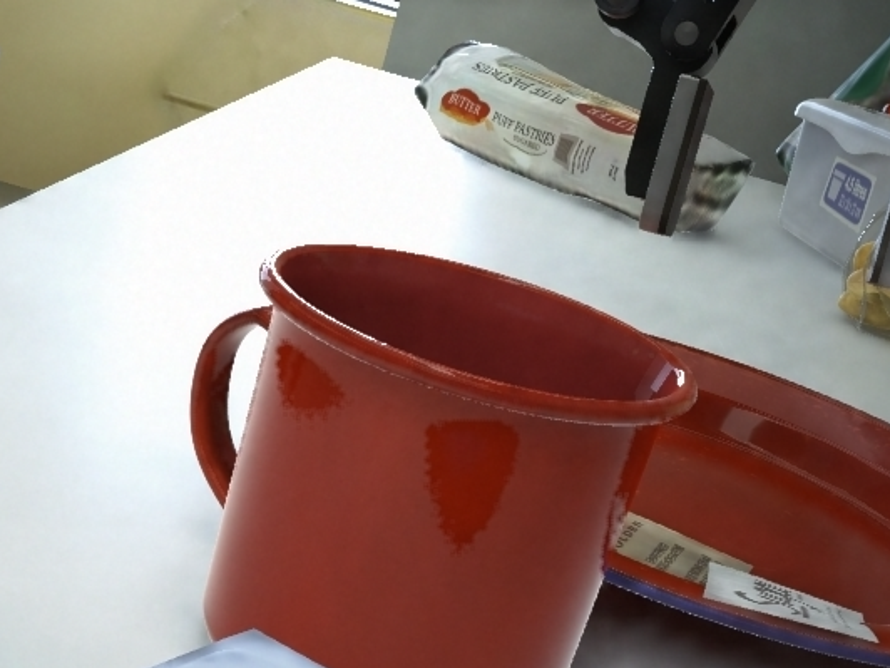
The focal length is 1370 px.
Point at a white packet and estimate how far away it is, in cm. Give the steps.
Pixel: (768, 595)
Edge pixels: (707, 579), (864, 622)
Span in pixels = √((864 - 707)² + (622 - 579)²) = 163 px
Real span ≈ 4.4 cm
Distance from the camera = focal length · real span / span in pixels = 1370 · 4.4 / 163 = 37.0 cm
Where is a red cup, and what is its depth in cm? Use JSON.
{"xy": [373, 538], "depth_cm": 24.9}
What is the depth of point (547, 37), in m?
1.522
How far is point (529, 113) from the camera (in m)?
1.032
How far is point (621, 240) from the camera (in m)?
0.901
